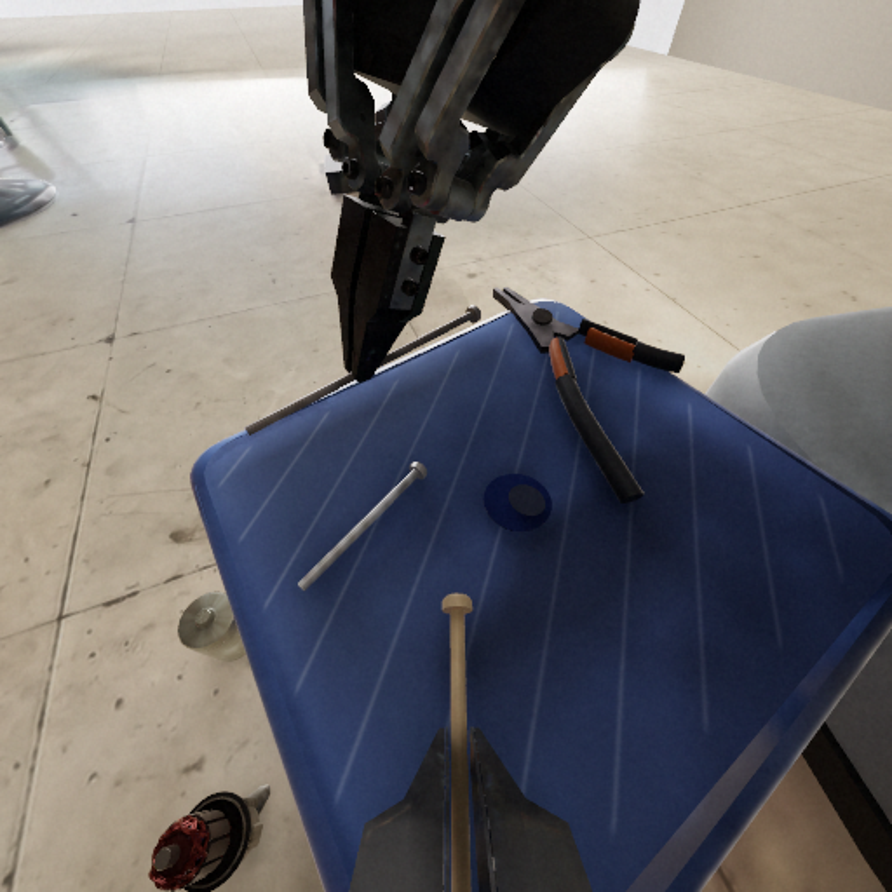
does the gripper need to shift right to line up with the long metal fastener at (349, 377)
No

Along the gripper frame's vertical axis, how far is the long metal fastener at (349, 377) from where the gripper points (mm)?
up 98

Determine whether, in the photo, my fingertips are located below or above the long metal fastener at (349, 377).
Below

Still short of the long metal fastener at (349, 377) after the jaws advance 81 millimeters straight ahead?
No

